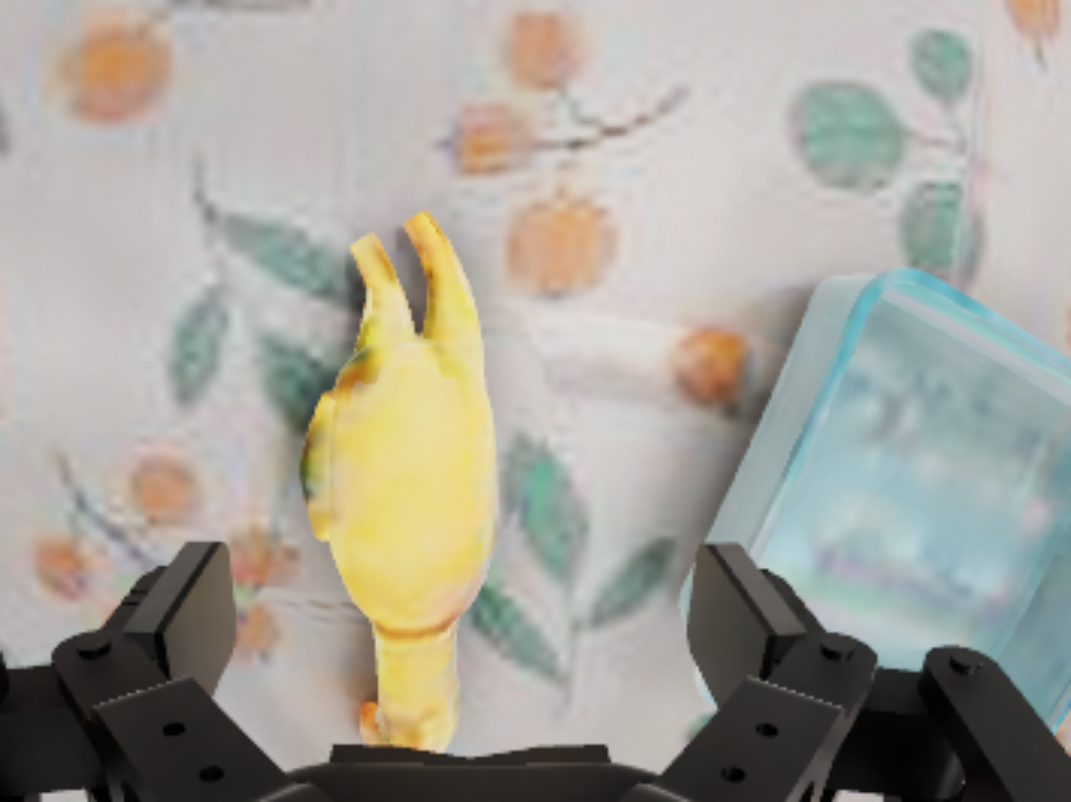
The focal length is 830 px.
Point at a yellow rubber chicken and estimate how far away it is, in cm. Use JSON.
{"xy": [422, 407], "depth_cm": 17.9}
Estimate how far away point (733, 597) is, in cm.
12.5
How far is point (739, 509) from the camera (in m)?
0.20
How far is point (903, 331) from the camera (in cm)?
20.2
